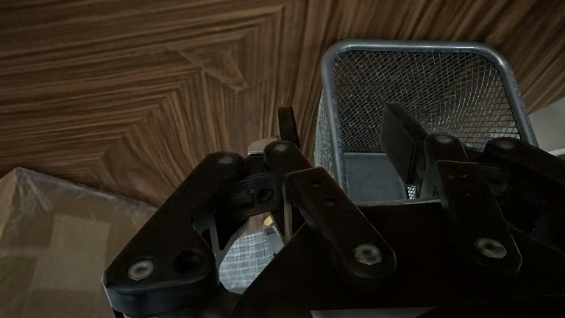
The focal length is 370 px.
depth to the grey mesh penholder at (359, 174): 273 mm.
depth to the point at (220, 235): 121 mm.
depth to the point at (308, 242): 88 mm.
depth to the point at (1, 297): 229 mm.
